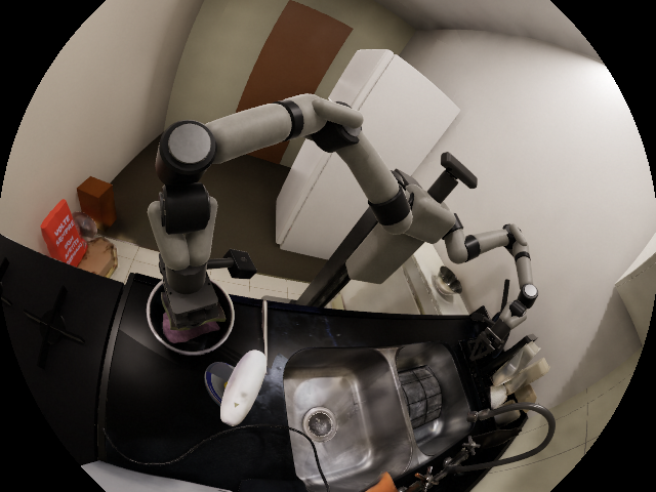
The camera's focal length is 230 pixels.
**how far away is the metallic bowl @ (444, 283) from the camera in this shot
(Unit: inches) A rough figure will do. Don't use digits.**
thirty-seven inches

**In this picture, how far from the camera is the red bag @ (69, 249) (inches)? A rough figure will do. Don't use digits.**
thirty inches

**How far away does the surface at (100, 363) sit from the point where this was shot (inches)? A rough figure will do. Don't use digits.**
nine inches

**Please identify which of the surface at (532, 228) and the surface at (198, 202) is nearest the camera.**
the surface at (198, 202)

**Estimate, in the real 3D scene, the distance from the metallic bowl @ (444, 283) to the red bag @ (69, 249). (Unit: inches) A rough figure will do. Don't use digits.**
eighty-five inches

**Nearer to camera: the surface at (427, 295), or the surface at (258, 224)?**
the surface at (427, 295)

